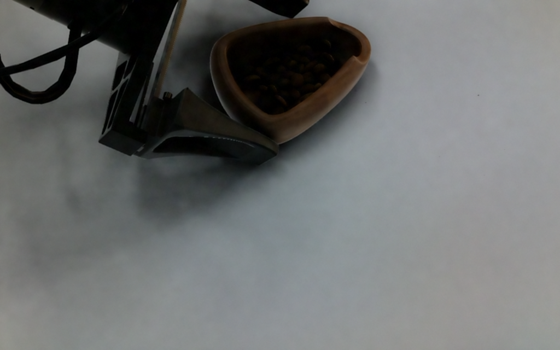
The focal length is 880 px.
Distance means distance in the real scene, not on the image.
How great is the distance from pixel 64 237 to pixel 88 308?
0.045 metres

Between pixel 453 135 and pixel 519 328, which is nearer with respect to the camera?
pixel 519 328

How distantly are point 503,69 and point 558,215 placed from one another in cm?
10.2

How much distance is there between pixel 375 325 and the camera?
45.9cm

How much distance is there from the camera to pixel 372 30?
55.3cm

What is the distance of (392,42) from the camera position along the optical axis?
1.800 ft

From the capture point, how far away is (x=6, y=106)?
52.6cm

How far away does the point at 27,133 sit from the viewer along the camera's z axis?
51.7cm

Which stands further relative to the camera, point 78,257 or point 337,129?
point 337,129

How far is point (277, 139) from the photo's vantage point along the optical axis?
1.628 feet

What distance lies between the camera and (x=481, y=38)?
0.550 metres

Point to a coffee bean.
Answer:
[283, 82]

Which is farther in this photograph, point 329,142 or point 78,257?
point 329,142

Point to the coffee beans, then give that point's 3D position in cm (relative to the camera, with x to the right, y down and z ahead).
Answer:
(267, 101), at (-0.7, -4.3, 51.6)

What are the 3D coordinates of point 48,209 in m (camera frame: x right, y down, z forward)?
(-0.130, 0.019, 0.493)

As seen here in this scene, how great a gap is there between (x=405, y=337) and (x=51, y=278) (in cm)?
19.2

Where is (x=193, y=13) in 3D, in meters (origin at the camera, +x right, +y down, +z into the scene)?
(-0.055, -0.103, 0.560)

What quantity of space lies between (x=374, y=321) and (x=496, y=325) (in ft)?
0.210

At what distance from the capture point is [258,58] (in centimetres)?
53.5
